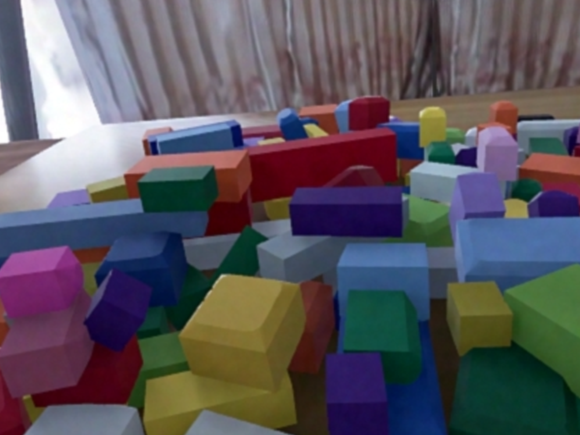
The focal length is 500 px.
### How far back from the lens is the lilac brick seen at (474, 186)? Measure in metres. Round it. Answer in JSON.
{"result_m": 0.11}

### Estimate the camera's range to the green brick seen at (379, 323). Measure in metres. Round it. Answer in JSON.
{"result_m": 0.08}

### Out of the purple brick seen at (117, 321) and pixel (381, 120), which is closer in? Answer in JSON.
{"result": "purple brick seen at (117, 321)"}

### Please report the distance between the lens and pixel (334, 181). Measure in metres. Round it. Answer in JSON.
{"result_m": 0.14}

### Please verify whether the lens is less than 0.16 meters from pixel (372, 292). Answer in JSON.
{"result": true}

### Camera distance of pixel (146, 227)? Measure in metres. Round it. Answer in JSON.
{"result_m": 0.12}

